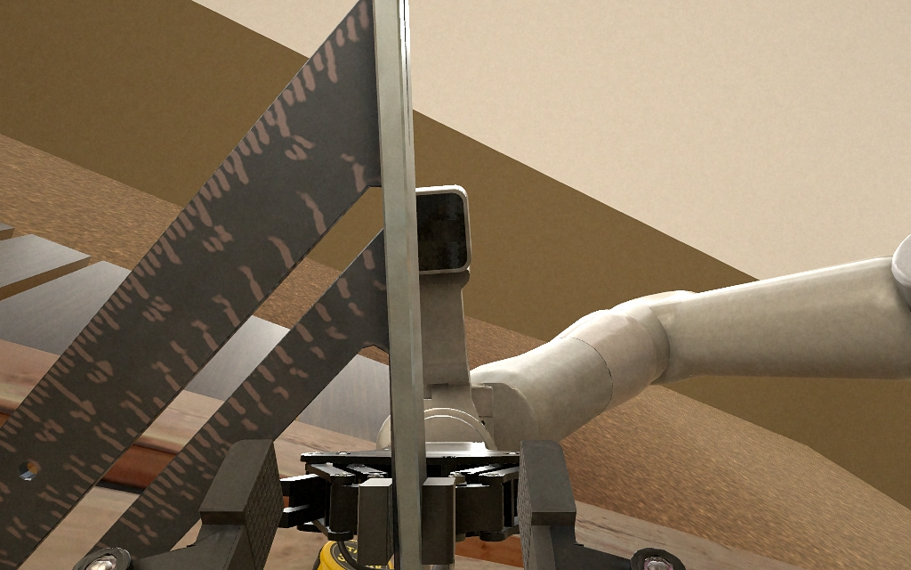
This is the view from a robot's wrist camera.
Question: offset fingertips→the spot at pixel (335, 353), gripper frame, all three axes
Roughly is fine. Reply in plain English.
Answer: The spot at pixel (335, 353) is 0.02 metres to the left, 0.01 metres up and 0.04 metres forward.

Question: Quick check: the spot at pixel (5, 441) or the spot at pixel (390, 223), which is closer to the claw? Reply in plain English.
Answer: Closer one's the spot at pixel (390, 223).

Question: Is the gap between the fingertips and the grey metal speed square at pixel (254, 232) smaller than 0.1 metres? Reply YES or NO.
Answer: YES

